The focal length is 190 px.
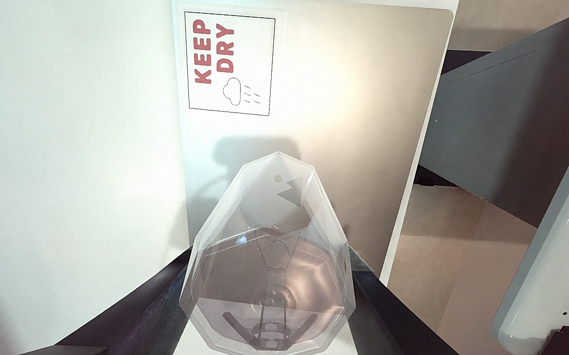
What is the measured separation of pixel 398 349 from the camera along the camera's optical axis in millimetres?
55

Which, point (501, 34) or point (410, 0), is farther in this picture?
point (501, 34)

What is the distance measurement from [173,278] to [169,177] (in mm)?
181

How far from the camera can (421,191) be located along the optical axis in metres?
0.98

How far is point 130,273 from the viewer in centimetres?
27.3

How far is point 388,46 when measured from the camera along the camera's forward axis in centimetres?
15.8

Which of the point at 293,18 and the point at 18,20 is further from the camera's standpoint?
the point at 18,20

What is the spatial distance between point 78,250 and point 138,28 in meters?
0.30

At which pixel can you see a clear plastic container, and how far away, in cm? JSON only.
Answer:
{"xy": [269, 274], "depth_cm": 6.6}

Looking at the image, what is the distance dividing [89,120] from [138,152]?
5.9 cm

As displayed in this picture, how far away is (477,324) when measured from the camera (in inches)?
47.76

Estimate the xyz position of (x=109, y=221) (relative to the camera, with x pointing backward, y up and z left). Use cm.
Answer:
(-24.9, -5.7, 22.7)

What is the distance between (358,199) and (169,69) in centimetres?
23.2

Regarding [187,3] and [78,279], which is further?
[78,279]

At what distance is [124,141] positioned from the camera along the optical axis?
0.22 meters

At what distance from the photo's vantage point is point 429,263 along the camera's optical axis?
1.10 meters

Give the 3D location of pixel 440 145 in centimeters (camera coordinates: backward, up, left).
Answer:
(-60.7, 10.3, -49.2)

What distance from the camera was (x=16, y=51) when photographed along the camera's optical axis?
0.644ft
